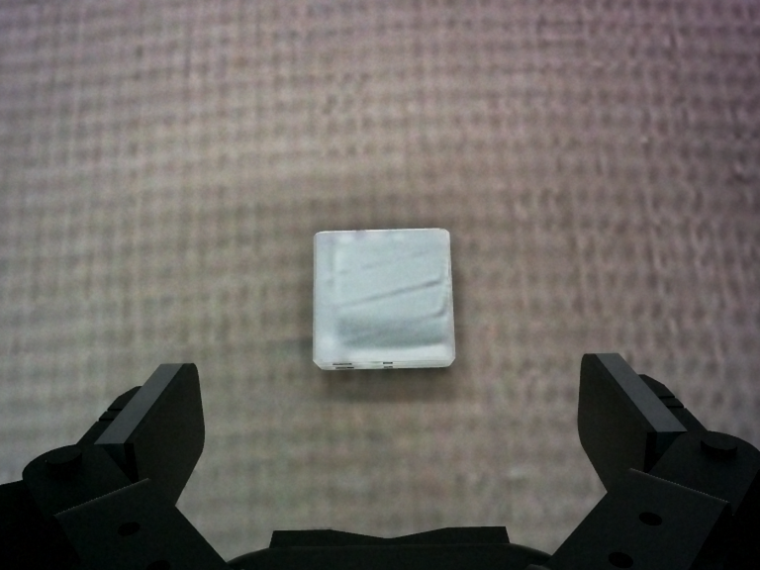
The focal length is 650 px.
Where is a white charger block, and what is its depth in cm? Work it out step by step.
Pixel: (360, 311)
Opposite edges: (381, 229), (384, 368)
Size in the image = √((384 - 381)² + (368 - 229)²) = 139 px
Physical size ≈ 5.1 cm
Depth = focal length · physical size / size in the image = 650 · 5.1 / 139 = 23.8 cm
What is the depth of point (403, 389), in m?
0.26
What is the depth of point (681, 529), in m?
0.07
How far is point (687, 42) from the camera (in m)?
0.29
